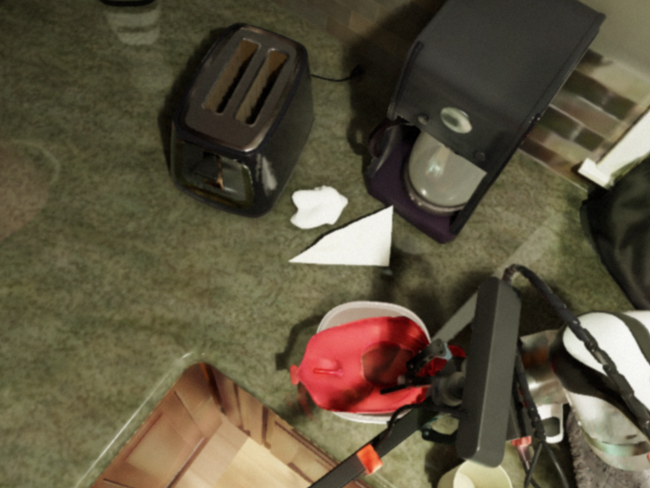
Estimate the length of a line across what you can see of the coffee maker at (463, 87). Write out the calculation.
Real size ≈ 18.4 cm
Edges: (408, 49), (528, 133)
Size in pixels = √((528 - 408)² + (133 - 49)²) = 146 px
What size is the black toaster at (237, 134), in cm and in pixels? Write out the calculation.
Real size ≈ 29.9 cm
Edges: (207, 205), (280, 34)
Size in pixels = √((280 - 207)² + (205 - 34)²) = 186 px
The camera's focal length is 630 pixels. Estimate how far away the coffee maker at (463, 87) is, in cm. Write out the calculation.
Depth = focal length × real size / size in pixels = 630 × 18.4 / 146 = 79.4 cm
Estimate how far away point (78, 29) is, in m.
1.197
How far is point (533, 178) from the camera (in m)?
1.149
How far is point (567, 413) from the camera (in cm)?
96.5
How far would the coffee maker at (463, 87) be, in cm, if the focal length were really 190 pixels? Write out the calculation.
Depth = focal length × real size / size in pixels = 190 × 18.4 / 146 = 23.9 cm
